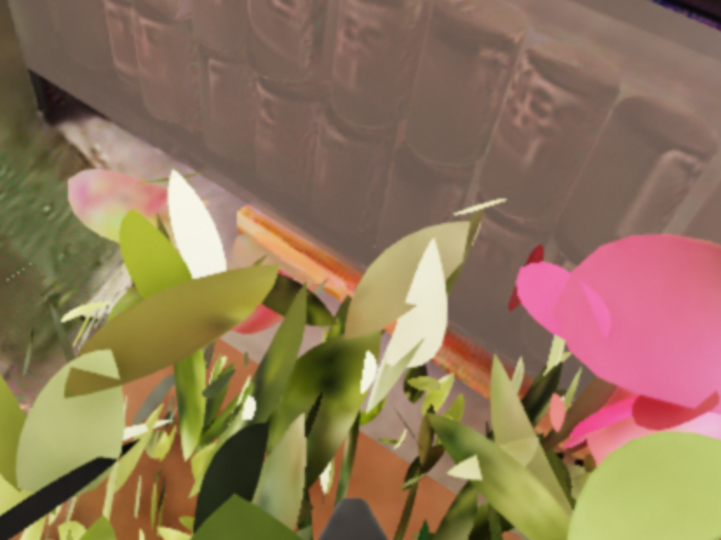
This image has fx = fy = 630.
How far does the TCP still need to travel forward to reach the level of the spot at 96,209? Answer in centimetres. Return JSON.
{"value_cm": 32.2}
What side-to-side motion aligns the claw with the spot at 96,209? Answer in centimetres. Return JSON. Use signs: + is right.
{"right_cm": -16.7}
